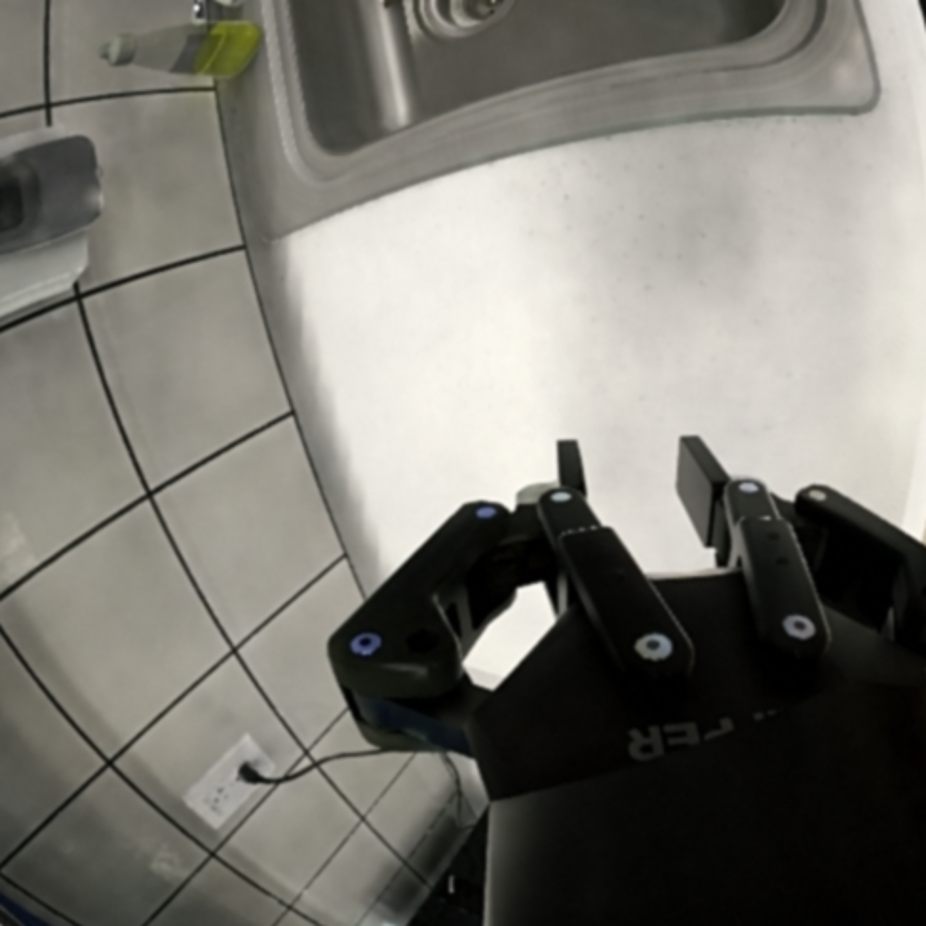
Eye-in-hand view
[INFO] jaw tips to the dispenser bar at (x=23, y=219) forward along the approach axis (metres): 0.086
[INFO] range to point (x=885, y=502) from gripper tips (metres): 0.258
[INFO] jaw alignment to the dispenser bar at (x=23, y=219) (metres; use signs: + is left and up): 0.374, 0.141
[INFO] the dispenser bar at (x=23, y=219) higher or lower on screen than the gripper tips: higher
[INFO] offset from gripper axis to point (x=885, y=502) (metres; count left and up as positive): -0.221, -0.076
